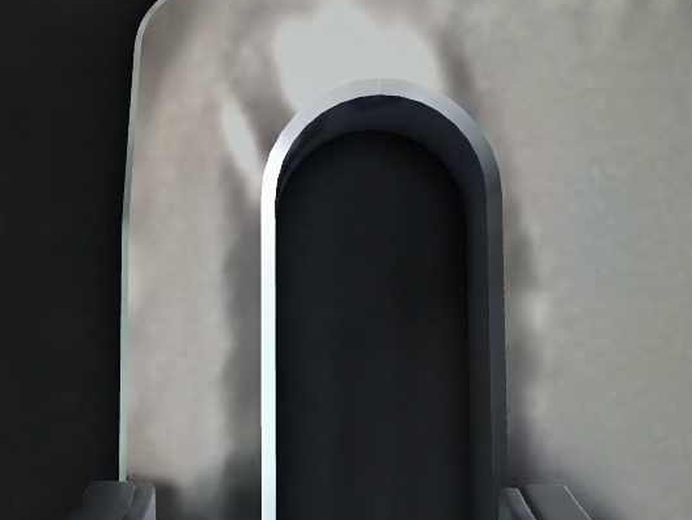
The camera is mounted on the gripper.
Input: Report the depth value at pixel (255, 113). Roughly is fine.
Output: 16 cm
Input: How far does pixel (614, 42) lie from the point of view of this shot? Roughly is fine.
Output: 17 cm
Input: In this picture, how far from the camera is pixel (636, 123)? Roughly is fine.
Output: 17 cm
